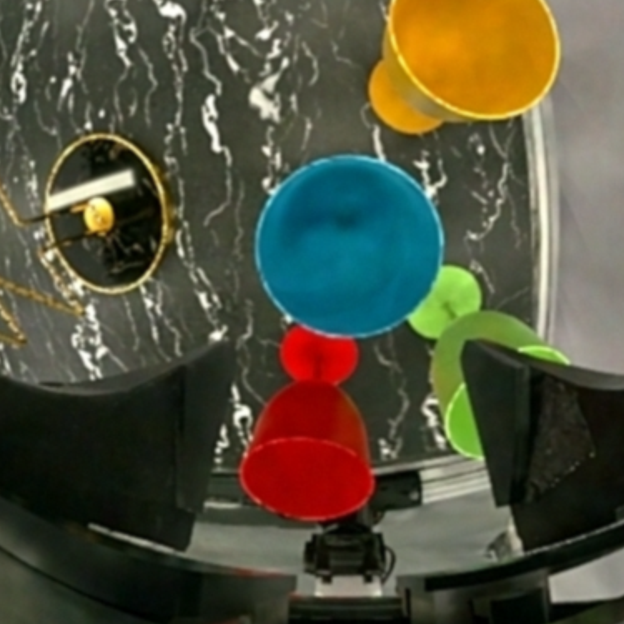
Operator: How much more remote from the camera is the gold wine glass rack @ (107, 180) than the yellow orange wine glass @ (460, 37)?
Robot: 12.5 centimetres
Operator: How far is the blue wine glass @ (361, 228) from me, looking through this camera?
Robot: 24.8 centimetres
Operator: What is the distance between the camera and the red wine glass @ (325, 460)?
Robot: 28.3 centimetres
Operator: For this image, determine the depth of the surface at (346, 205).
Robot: 24.8 centimetres
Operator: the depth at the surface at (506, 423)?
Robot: 9.2 centimetres
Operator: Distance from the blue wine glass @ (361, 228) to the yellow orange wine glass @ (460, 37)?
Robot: 14.9 centimetres
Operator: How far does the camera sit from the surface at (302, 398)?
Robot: 24.1 centimetres
